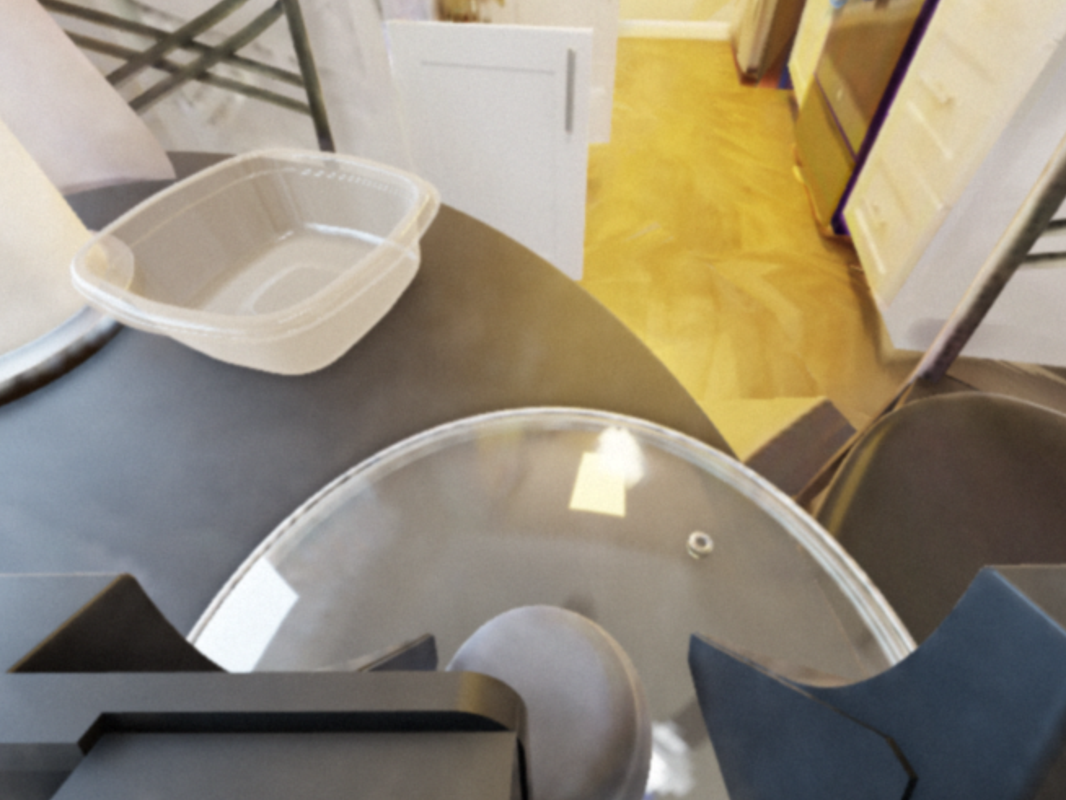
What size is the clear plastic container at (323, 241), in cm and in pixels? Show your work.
Actual size ≈ 16.1 cm
Opposite edges: (137, 206), (400, 294)
Size in pixels = sqrt((400 - 137)^2 + (294 - 206)^2) = 277 px
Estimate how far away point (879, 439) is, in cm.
57.5
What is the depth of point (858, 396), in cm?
120.8
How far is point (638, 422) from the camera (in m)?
0.243
